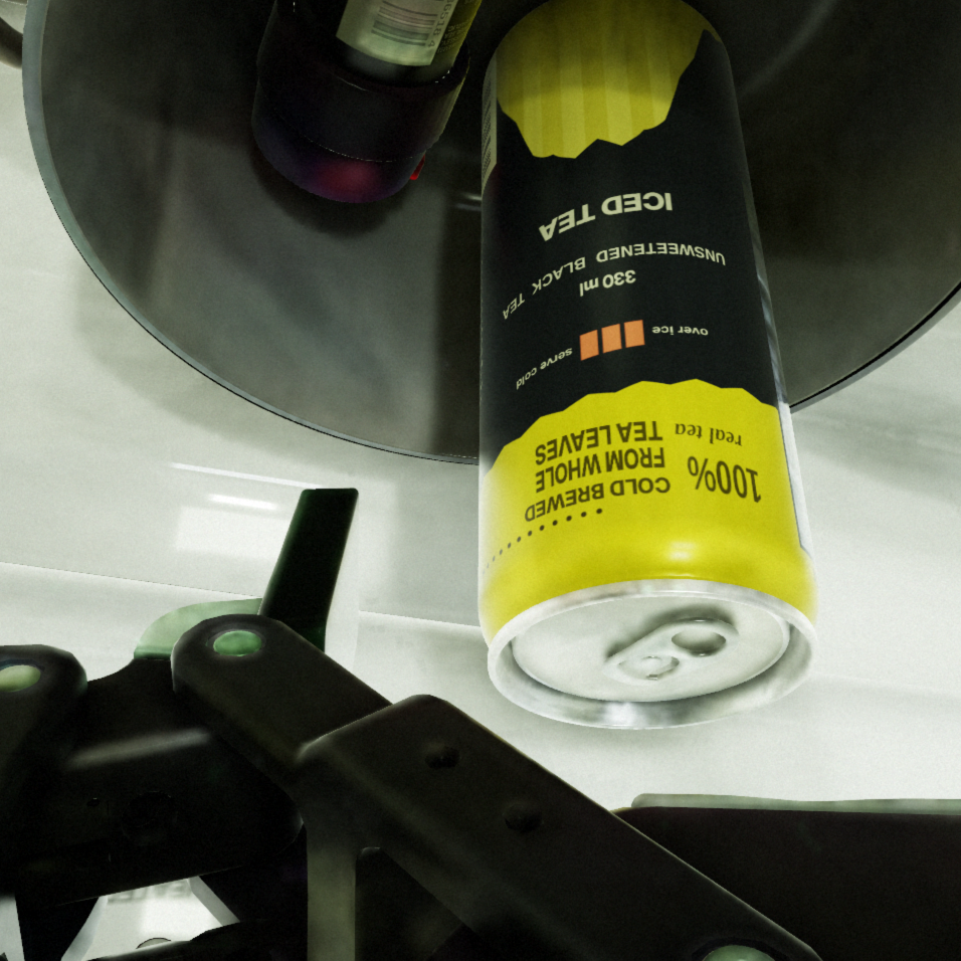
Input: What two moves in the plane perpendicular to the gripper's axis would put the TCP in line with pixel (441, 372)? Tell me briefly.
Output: Go 33 millimeters left and 11 millimeters down.
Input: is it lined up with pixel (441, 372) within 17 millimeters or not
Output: no
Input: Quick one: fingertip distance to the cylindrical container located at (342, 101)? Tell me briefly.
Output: It measures 113 millimeters.
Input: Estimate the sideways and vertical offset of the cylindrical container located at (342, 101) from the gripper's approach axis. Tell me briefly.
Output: The gripper should go 51 millimeters left and 51 millimeters up.
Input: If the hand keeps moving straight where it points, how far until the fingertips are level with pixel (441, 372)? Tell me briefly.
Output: Around 107 millimeters forward.
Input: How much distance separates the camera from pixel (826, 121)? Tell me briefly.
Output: Depth: 269 millimeters.
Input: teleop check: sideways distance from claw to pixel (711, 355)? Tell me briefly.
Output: 13 millimeters right or so.
